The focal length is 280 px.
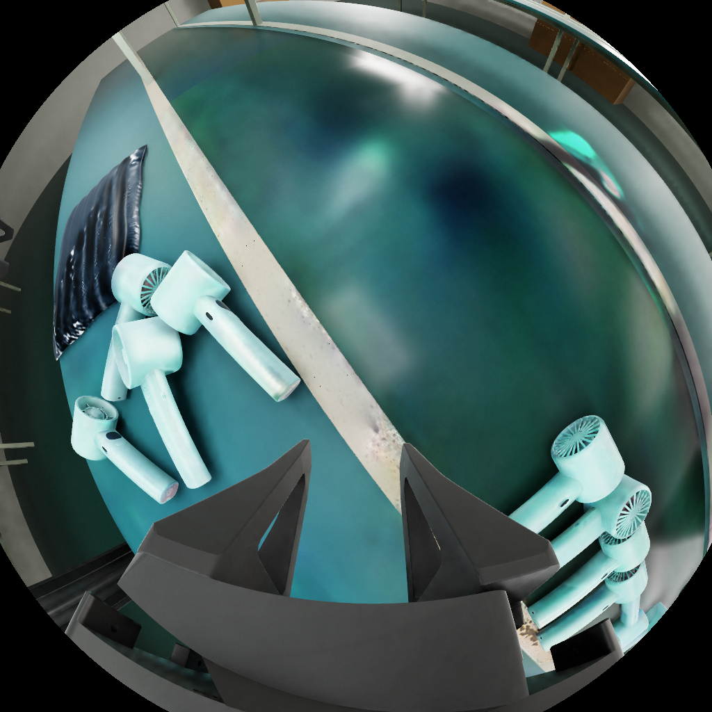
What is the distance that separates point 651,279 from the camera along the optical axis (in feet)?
0.640

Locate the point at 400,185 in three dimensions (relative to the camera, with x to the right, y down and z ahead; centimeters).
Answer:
(4.3, -16.4, 23.1)

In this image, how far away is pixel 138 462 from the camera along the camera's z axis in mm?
191

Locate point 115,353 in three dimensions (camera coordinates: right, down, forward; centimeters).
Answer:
(-21.4, -0.2, 18.2)

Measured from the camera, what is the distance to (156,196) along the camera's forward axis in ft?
0.862

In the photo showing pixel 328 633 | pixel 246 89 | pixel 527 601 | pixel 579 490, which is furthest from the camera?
pixel 246 89

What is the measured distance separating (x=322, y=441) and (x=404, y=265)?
15.7 centimetres

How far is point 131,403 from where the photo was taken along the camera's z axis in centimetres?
22.6

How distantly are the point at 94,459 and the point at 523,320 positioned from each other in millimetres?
441

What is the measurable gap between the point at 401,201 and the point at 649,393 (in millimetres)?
343

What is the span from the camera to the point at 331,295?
22.1 cm

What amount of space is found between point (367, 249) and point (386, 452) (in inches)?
6.53

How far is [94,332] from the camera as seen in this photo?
9.61 inches

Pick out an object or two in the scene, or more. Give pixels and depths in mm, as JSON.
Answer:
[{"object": "beige worn rail", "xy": [249, 259], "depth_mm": 230}, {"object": "handheld fan", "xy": [194, 303], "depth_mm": 188}]

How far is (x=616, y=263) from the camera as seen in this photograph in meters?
0.203

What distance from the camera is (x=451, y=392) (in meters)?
0.204

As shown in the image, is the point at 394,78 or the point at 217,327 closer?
the point at 217,327

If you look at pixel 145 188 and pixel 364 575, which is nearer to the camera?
pixel 364 575
